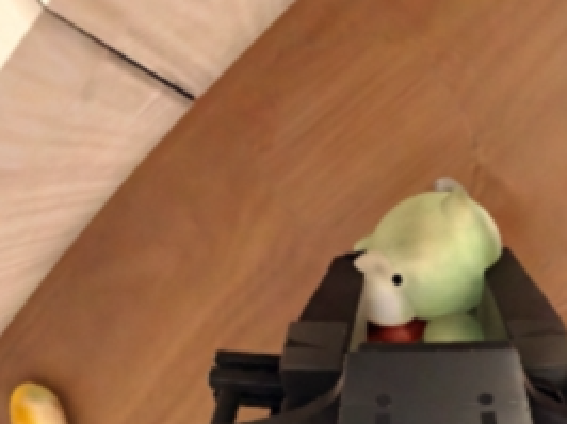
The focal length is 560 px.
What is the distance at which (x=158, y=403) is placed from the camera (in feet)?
0.89

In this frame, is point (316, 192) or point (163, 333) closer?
point (316, 192)

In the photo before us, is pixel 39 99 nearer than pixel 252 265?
Yes

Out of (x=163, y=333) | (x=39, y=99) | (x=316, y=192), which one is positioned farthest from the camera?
(x=163, y=333)

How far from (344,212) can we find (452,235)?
0.288ft

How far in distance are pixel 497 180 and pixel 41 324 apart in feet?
0.77

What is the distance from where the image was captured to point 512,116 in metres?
0.20

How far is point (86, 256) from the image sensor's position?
0.838 ft

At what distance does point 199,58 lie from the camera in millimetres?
175

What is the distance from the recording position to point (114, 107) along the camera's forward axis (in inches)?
5.91

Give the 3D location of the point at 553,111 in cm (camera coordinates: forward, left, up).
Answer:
(19.3, -10.3, 3.7)

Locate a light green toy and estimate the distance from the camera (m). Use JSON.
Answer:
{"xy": [429, 292], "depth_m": 0.139}

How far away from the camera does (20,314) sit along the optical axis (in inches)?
10.88

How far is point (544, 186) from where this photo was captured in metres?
0.20

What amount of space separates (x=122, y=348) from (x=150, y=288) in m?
0.04

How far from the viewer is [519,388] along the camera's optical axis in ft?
0.24

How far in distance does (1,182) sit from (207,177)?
0.366ft

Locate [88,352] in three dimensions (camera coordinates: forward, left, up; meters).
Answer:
(0.272, 0.101, -0.073)

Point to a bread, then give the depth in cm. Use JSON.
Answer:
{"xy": [37, 410], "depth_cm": 26.9}
